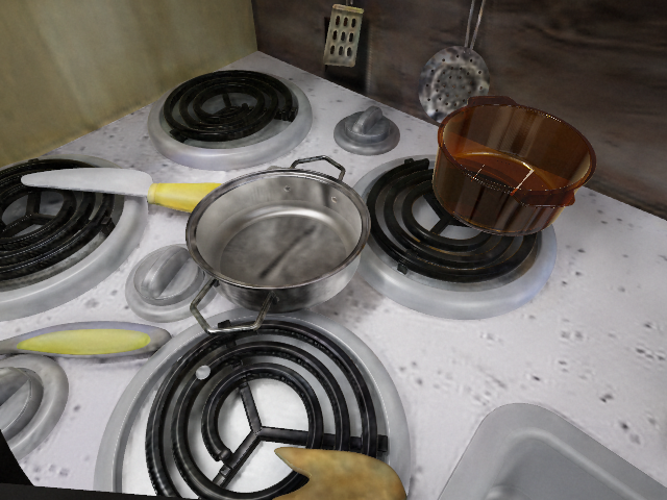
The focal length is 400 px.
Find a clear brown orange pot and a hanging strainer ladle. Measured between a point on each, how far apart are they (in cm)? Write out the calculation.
Clear brown orange pot: pixel (500, 158), depth ~ 27.9 cm
Hanging strainer ladle: pixel (428, 90), depth ~ 30.3 cm
Gap across the image ~ 7.2 cm
Depth gap = 30.3 - 27.9 = 2.4 cm
Total distance = sqrt(gap across the image**2 + depth gap**2) = sqrt(7.2**2 + 2.4**2) = 7.6 cm
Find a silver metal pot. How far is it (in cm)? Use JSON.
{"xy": [285, 233], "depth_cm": 25.0}
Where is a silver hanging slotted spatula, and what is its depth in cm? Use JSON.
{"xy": [334, 59], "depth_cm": 33.4}
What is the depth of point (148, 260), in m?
0.23
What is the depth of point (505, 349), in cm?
21.1
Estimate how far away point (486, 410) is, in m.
0.19
